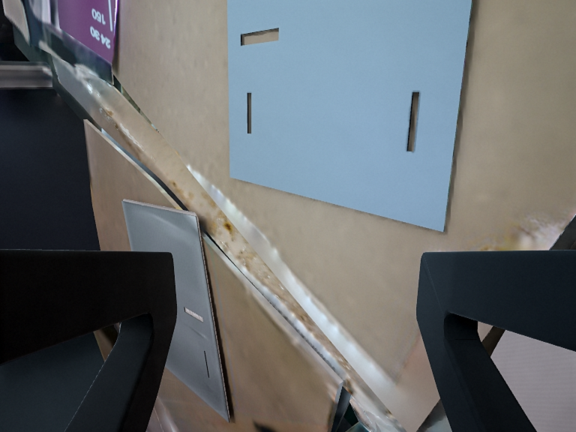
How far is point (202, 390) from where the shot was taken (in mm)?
462

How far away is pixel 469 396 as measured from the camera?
2.52 inches

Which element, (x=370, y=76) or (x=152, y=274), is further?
(x=370, y=76)

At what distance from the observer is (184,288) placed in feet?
1.44

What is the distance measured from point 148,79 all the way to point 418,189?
13.11 inches

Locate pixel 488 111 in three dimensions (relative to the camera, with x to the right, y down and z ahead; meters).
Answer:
(0.091, -0.047, 0.194)

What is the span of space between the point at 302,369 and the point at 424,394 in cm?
9.9

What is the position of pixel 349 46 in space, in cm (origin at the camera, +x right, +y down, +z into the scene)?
(3.5, -9.5, 24.2)

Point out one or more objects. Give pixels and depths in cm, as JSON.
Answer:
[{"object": "light grey plate", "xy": [359, 142], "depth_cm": 24.7}]

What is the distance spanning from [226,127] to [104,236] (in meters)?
0.37

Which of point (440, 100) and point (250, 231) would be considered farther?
point (250, 231)

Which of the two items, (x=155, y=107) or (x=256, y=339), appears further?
(x=155, y=107)

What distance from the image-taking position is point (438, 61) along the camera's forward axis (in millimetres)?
204

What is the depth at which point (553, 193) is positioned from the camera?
179mm

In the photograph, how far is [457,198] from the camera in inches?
8.30

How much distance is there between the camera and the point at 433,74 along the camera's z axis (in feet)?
0.68

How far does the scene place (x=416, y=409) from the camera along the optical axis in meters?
0.25

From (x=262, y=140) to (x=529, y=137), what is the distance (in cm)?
18.0
